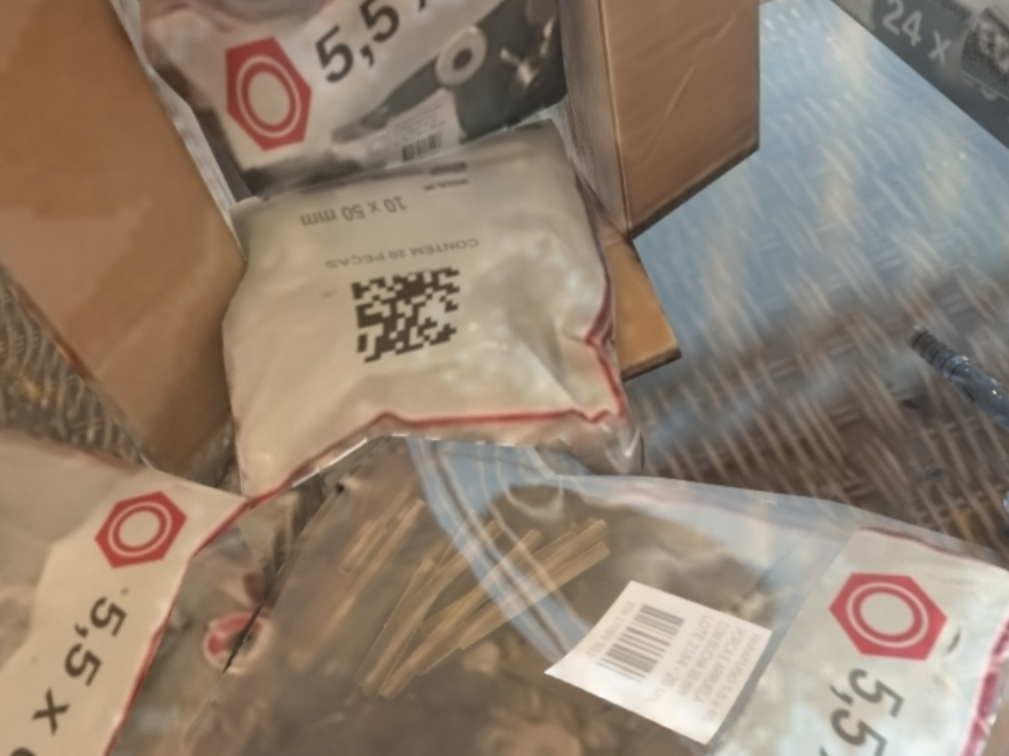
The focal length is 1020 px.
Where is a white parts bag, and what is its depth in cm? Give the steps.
Pixel: (336, 299)
Edge pixels: (223, 352), (613, 294)
Apparent size = √((613 − 223)² + (352 − 294)²) = 394 px
Real size ≈ 13.5 cm
Distance = focal length × real size ÷ apparent size = 1020 × 13.5 ÷ 394 = 34.9 cm
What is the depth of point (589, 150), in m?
0.42
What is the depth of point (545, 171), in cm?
37.7
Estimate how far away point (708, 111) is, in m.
0.40
